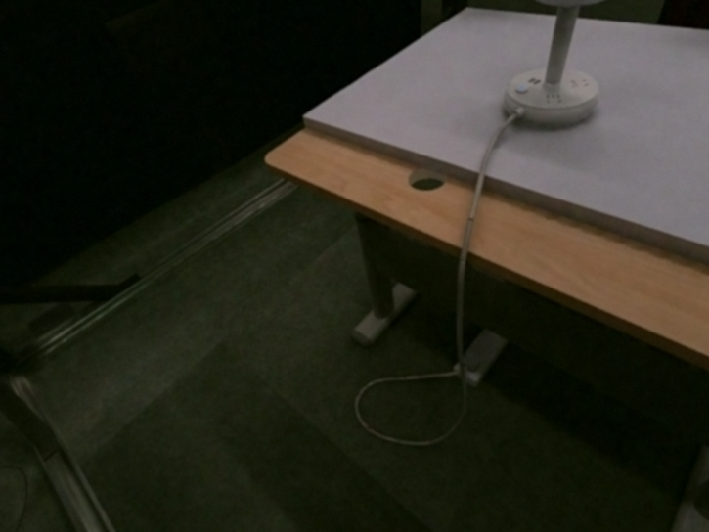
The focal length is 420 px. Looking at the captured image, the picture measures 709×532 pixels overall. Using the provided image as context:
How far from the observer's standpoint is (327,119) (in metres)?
0.67

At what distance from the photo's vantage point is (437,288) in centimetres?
82.5

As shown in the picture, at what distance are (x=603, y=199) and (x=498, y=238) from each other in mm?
115

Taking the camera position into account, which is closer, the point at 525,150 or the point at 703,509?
the point at 525,150

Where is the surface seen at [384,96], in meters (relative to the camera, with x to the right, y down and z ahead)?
(0.050, -0.277, 0.690)

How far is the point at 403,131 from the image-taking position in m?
0.61

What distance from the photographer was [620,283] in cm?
40.7

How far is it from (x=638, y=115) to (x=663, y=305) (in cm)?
29.7

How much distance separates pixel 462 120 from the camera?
60.4cm

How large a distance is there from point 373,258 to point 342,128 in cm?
34.0

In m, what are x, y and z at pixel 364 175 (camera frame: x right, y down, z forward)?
(0.014, -0.125, 0.586)

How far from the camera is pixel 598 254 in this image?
1.423 feet

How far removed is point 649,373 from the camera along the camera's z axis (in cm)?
60.1

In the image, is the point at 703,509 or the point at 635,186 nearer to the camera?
the point at 635,186

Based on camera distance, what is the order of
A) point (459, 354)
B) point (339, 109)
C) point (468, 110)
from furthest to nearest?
1. point (339, 109)
2. point (468, 110)
3. point (459, 354)

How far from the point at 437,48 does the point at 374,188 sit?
15.60 inches

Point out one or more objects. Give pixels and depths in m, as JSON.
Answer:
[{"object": "white table lamp", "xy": [549, 88], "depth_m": 0.566}, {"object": "white lamp power cord", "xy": [459, 421], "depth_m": 0.733}]

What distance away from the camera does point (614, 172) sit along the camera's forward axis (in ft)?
1.58
